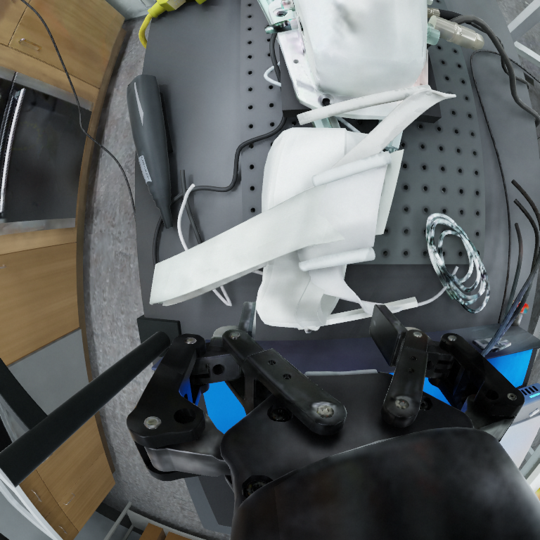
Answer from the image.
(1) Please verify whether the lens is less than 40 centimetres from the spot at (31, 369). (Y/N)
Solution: N
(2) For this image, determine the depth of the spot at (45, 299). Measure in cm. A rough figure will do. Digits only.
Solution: 94
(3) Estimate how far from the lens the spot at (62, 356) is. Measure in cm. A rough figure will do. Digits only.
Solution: 106
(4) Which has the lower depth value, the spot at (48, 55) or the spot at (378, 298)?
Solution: spot at (378, 298)
